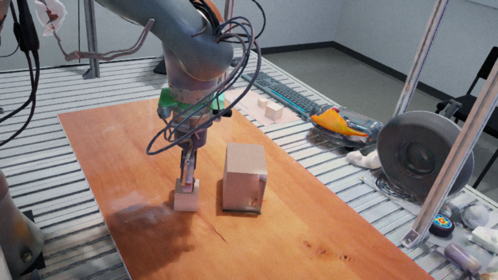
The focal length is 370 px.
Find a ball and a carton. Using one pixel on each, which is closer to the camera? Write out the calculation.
Ball: at (471, 213), depth: about 100.2 cm
Carton: at (240, 179), depth: about 90.0 cm
Compare the depths: 90.0 < 100.2
Closer: carton
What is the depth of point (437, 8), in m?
1.136
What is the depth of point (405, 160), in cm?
109.9
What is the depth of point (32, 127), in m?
1.159
